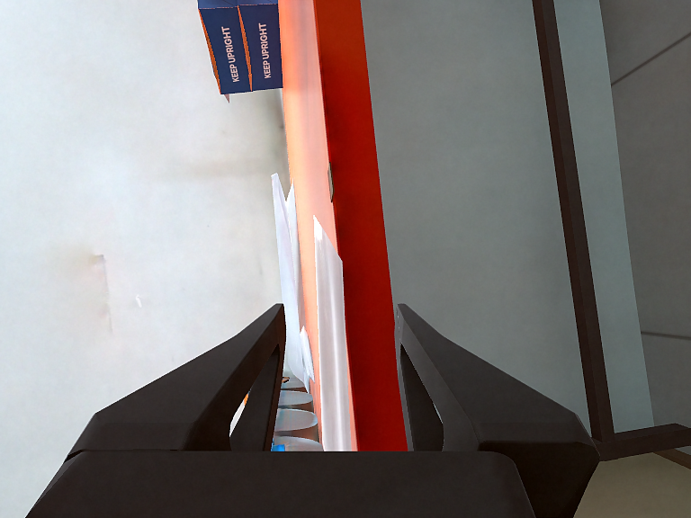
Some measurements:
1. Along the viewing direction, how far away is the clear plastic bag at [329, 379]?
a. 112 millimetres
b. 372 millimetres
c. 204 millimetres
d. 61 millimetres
c.
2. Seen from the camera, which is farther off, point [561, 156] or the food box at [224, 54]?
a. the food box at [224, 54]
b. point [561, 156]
b.
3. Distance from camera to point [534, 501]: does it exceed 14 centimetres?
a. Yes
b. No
b.
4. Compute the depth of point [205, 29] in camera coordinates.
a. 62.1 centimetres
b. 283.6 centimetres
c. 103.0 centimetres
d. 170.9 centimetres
a.
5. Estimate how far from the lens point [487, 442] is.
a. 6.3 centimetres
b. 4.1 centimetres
a.
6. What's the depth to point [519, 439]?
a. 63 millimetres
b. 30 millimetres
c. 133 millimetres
a.
